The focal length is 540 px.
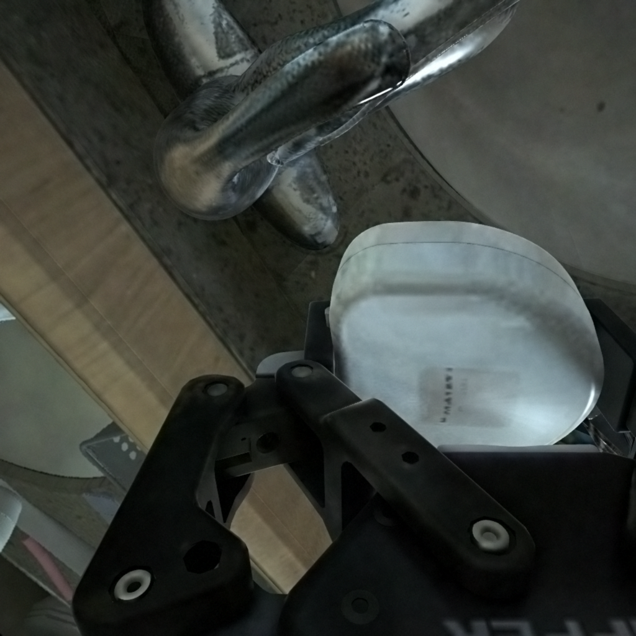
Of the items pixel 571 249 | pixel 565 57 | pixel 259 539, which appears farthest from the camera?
pixel 565 57

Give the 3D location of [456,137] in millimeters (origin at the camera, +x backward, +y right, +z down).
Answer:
(-355, 92, -119)

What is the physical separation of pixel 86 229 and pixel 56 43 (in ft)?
0.311

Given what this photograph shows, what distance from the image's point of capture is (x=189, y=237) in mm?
282

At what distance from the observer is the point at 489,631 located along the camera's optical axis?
69 mm

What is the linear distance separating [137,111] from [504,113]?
253mm

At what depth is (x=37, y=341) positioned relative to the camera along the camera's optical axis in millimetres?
205

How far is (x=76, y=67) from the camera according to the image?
0.820ft

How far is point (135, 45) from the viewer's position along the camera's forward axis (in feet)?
0.926

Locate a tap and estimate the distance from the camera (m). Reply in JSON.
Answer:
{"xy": [235, 166], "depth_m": 0.182}

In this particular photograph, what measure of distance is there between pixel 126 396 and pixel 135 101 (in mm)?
157

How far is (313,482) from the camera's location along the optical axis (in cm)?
12.2

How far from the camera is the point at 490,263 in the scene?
11.7 cm

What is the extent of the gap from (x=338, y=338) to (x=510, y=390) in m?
0.045

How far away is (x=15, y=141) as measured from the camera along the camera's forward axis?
204mm

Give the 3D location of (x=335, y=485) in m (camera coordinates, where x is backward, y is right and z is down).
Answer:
(-0.105, 0.003, 0.033)

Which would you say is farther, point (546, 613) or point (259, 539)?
point (259, 539)

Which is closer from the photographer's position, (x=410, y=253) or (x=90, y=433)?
(x=410, y=253)
